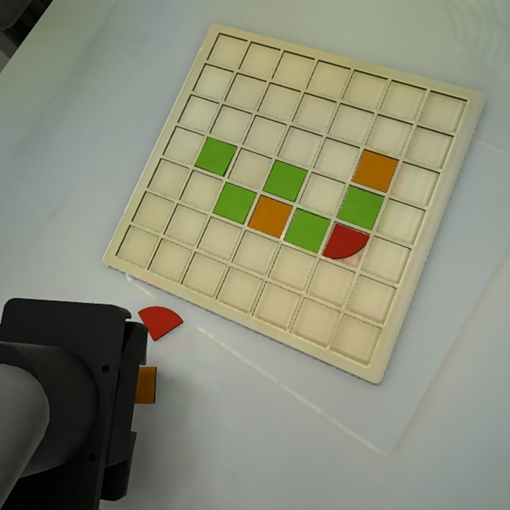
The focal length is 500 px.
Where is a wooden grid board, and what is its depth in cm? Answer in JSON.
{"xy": [166, 205], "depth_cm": 38.9}
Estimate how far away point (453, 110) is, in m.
0.366
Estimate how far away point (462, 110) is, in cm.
36.5
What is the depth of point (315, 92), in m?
0.386
